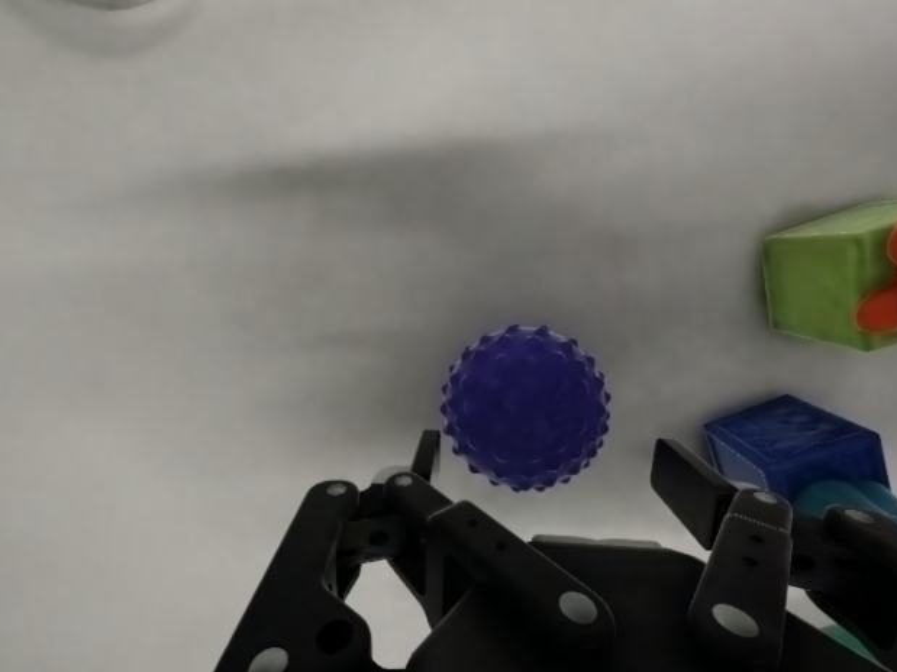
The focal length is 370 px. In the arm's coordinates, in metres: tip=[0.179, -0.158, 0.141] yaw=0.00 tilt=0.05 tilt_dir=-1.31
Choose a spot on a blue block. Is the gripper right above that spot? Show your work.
Blue block: at (836, 446)
Going straight down, the gripper lands at: (514, 380)
Offset right in the image ≈ 0.151 m
Offset up in the image ≈ -0.011 m
Image right, in the arm's axes = (cos(yaw), sin(yaw)) = (cos(0.00), sin(0.00)) = (1.000, 0.000)
Image up, in the arm's axes = (-sin(yaw), cos(yaw)) = (0.000, 1.000)
Move = offset right × image right + offset up × image up = 0.151 × (1.000, 0.000) + (-0.011) × (0.000, 1.000) = (0.151, -0.011) m
Goal = tip + move = (0.179, -0.158) + (0.151, -0.011) = (0.330, -0.169) m
Length of the move = √(0.151² + (-0.011)²) = 0.151 m
Lined up (within 0.02 m)? 0.151 ≥ 0.02, so no
